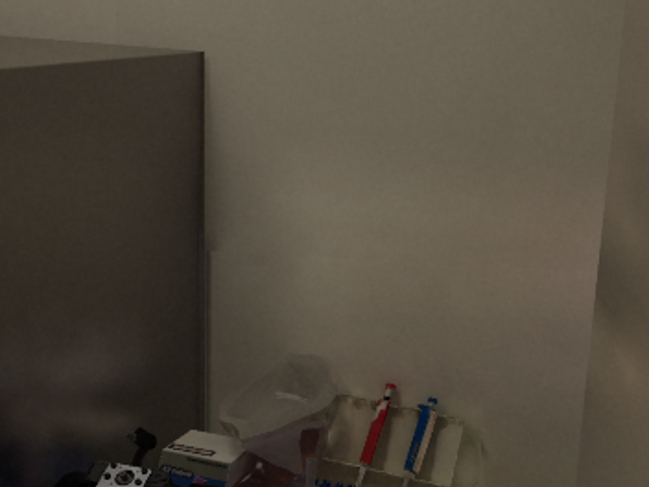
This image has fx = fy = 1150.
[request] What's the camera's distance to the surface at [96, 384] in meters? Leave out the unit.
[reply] 1.87
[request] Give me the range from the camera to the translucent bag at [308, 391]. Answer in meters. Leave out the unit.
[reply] 2.10
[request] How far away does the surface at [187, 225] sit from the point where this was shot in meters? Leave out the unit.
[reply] 2.08
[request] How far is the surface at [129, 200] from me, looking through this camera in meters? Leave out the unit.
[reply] 1.90
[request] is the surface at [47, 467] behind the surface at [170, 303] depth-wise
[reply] Nope
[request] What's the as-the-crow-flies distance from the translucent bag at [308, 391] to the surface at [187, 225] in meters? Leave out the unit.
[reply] 0.37
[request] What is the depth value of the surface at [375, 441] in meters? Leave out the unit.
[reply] 2.00
